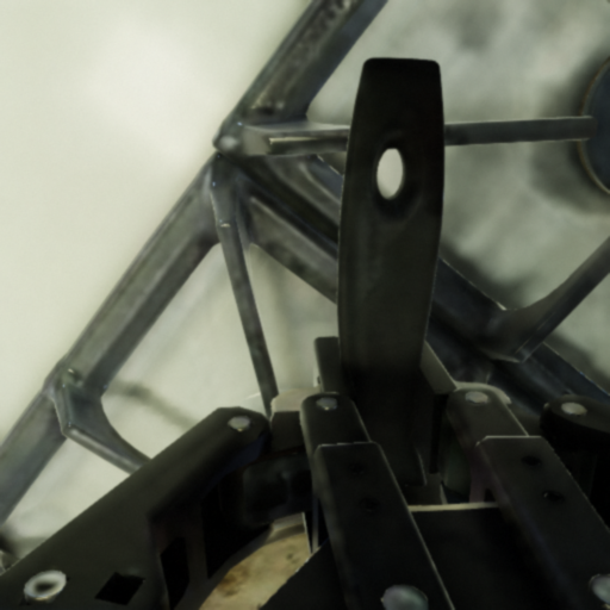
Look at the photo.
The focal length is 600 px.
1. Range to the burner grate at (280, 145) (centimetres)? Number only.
18.9
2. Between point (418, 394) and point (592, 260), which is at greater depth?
point (592, 260)
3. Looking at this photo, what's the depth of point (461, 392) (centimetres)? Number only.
12.9
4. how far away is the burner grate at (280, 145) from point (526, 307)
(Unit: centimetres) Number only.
11.1
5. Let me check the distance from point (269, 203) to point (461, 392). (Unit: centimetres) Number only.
11.4
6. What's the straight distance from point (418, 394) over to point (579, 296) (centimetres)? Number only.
9.8
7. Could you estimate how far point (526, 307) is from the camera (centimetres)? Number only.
22.7
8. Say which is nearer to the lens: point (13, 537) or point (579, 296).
point (579, 296)
